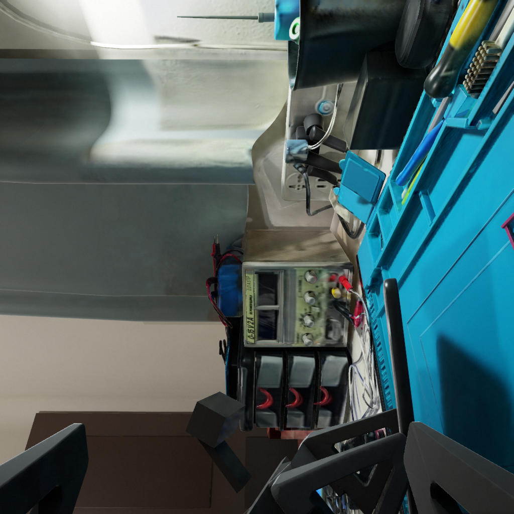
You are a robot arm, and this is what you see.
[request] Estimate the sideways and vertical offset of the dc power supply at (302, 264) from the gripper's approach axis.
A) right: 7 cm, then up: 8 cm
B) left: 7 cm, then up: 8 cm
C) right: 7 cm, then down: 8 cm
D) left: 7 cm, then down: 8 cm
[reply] C
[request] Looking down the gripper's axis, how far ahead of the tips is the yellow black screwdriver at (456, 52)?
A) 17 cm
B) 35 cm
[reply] A
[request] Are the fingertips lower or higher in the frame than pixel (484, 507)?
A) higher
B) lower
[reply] A
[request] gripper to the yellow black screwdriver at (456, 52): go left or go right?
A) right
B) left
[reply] A
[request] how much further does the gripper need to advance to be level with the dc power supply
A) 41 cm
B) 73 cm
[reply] A
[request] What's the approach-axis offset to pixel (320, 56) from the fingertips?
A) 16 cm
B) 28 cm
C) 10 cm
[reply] B
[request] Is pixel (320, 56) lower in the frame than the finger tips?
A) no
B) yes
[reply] A
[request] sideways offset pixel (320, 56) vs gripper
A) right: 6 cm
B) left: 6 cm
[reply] A
